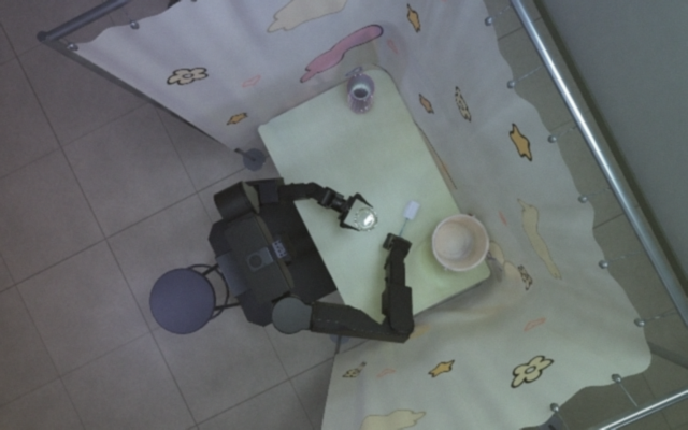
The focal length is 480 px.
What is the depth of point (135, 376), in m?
2.759
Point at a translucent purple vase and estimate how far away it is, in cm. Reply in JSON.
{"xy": [361, 99], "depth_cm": 178.5}
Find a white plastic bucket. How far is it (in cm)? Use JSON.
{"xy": [455, 235], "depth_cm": 197.3}
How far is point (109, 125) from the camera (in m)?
2.782
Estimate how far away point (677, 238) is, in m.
2.512
